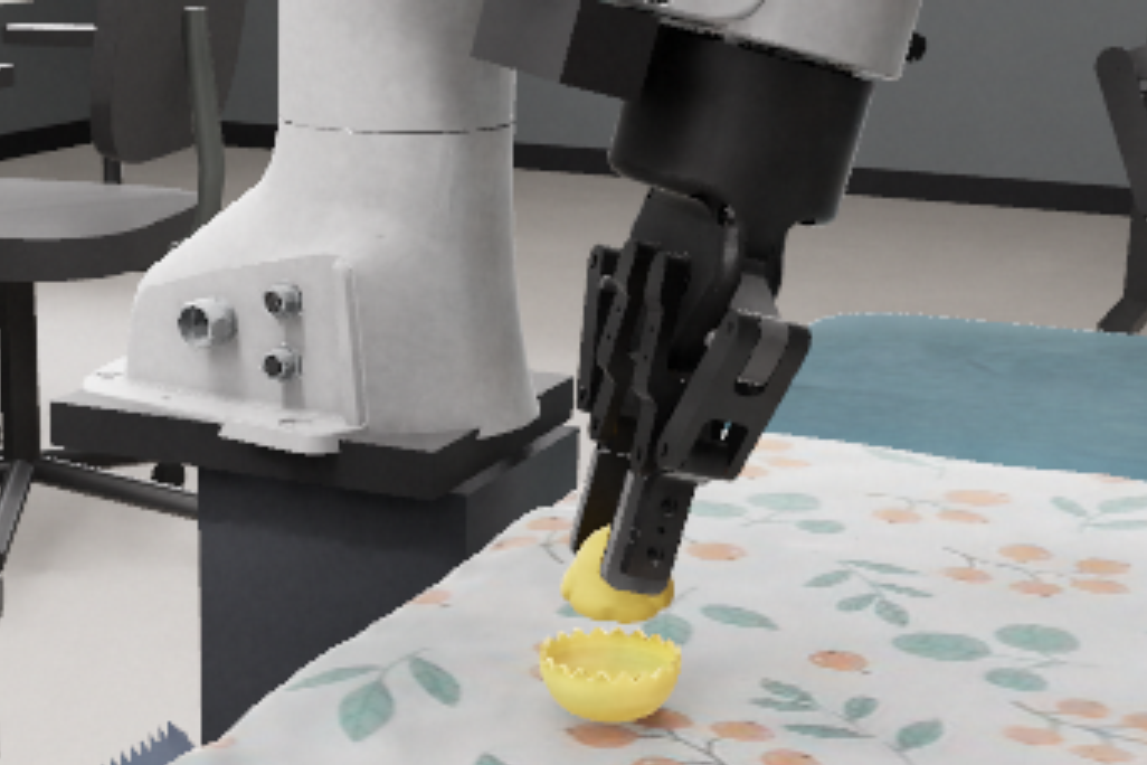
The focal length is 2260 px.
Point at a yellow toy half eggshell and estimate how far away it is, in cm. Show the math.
Position in the image: (575, 662)
Edge pixels: (539, 674), (679, 674)
Size in the image = 679 - 539 = 140 px
Actual size: about 4.6 cm
Depth = focal length * actual size / size in the image = 2260 * 4.6 / 140 = 74.3 cm
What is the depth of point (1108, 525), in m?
0.980
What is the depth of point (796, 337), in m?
0.665
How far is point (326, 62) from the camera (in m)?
1.011
